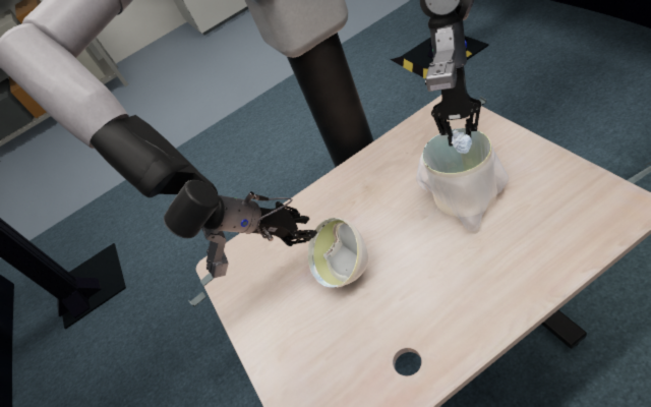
What's farther from the viewpoint: the tabletop bin at pixel column 482, row 176 or the point at column 109, row 228?

point at column 109, row 228

What's farther from the viewpoint: the point at column 94, row 141 or the white crumpled paper ball at pixel column 460, row 139?

white crumpled paper ball at pixel column 460, row 139

What's farther from the viewpoint: the point at column 414, row 73 or the point at column 571, row 363?

point at column 414, row 73

What's farther from the viewpoint: the point at column 96, row 361 or the point at column 254, row 101?

point at column 254, row 101

Roughly how far is the tabletop bin at pixel column 482, row 176 from the white crumpled paper ball at pixel column 460, row 139 in the actual scene? (Unit: centimeters)

8

Please tell me the depth of the point at column 398, row 135 as seen from the camera. (Unit: centimeters)

122

